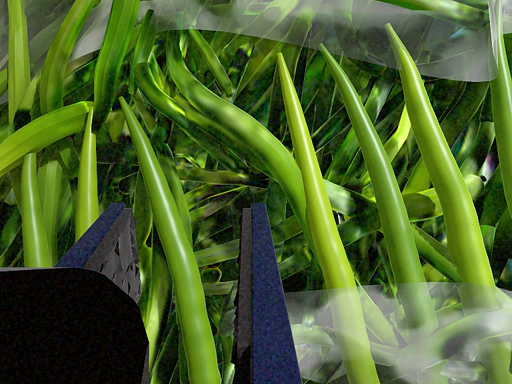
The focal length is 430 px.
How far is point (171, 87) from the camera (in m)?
0.194
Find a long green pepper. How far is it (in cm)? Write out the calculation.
Position in the image: (439, 157)
Edges: (428, 172), (456, 164)
Apparent size = sqrt((456 - 428)**2 + (172 - 164)**2) = 29 px
True size ~ 1.1 cm
Distance from the camera = focal length * true size / apparent size = 430 * 1.1 / 29 = 16.3 cm
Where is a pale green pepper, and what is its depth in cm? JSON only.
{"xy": [338, 268], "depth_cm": 17.6}
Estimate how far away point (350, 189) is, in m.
0.198
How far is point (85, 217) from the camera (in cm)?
18.7
